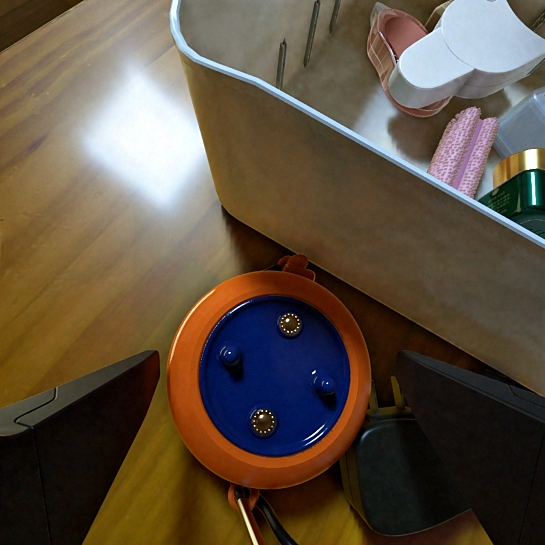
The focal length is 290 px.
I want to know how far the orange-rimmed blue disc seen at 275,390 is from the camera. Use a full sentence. From where the picture was taken, the orange-rimmed blue disc seen at 275,390 is about 4.1 inches away.
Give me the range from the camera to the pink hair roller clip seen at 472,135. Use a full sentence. The pink hair roller clip seen at 472,135 has a depth from the camera of 6.4 inches.
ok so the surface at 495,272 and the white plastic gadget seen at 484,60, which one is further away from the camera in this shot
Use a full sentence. Of the surface at 495,272 and the white plastic gadget seen at 484,60, the camera is farther from the white plastic gadget seen at 484,60.
